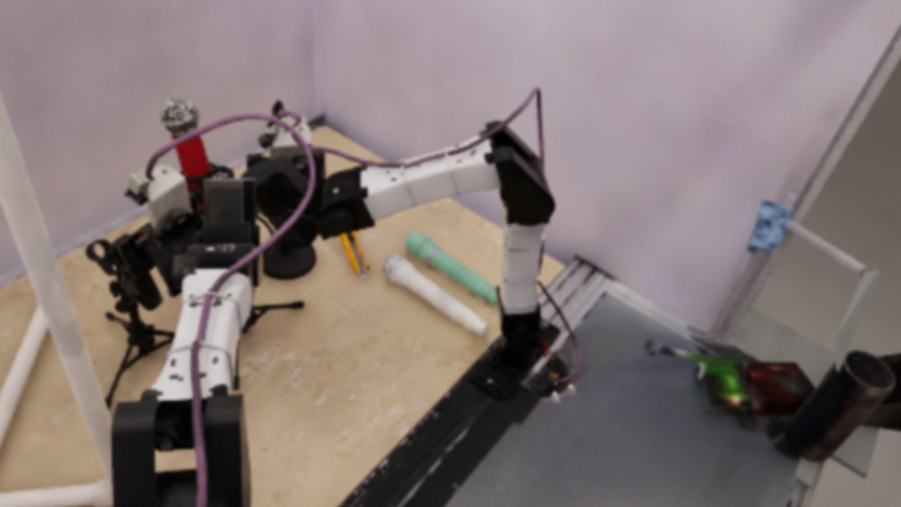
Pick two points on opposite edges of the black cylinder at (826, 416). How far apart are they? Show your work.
Physical span ≈ 20.7 cm
Opposite edges: (794, 451), (881, 359)
Apparent span = √((881 − 794)² + (451 − 359)²) = 127 px
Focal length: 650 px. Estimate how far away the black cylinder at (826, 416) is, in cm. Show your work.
Depth = focal length × physical span / apparent span = 650 × 20.7 / 127 = 105.9 cm
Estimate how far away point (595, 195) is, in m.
1.27
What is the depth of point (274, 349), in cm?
110.1
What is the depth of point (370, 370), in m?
1.09
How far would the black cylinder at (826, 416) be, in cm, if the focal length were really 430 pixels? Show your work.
Depth = focal length × physical span / apparent span = 430 × 20.7 / 127 = 70.1 cm
